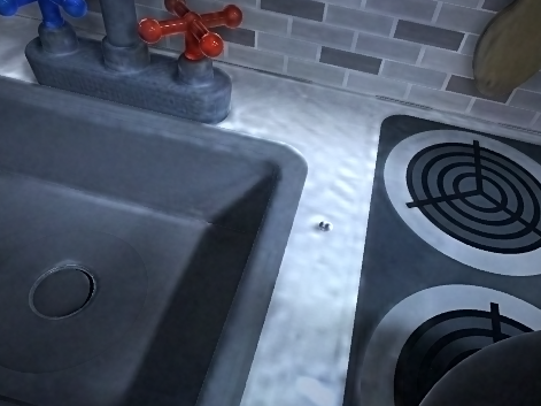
**Is the camera closer to the surface at (21, 182) than to the wooden utensil seen at (538, 31)? (Y/N)**
N

**Verify: the blue cross tap handle seen at (9, 2) has smaller depth from the camera than the surface at (225, 399). (Y/N)**
N

**Distance of the red cross tap handle seen at (195, 23) from camera < 10cm? (Y/N)**
N

**is the surface at (205, 45) behind the surface at (110, 280) depth-wise
(Y/N)**
N

**How far does the camera sit from the surface at (184, 313)? Answer in centimeters. A rough figure will do.**
26cm

**Which of these two is further from the camera: the surface at (440, 332), the surface at (102, 399)?**
the surface at (102, 399)

